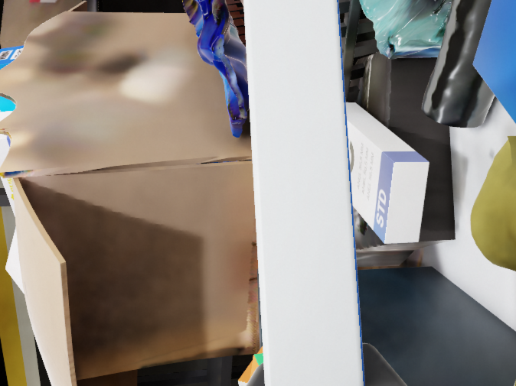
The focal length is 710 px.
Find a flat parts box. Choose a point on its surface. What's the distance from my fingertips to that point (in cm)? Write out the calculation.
Where the fingertips would meet: at (316, 384), depth: about 11.3 cm
Flat parts box: at (308, 38), depth: about 9.4 cm
Forward = object depth - fingertip depth = 9.4 - 11.3 = -1.9 cm
Right of the fingertips: about -0.1 cm
Down from the fingertips: about -5.1 cm
Distance = sqrt(forward^2 + right^2 + down^2) = sqrt((-1.9)^2 + (-0.1)^2 + (-5.1)^2) = 5.4 cm
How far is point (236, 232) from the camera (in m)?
0.568
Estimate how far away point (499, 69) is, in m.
0.257
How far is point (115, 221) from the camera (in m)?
0.534
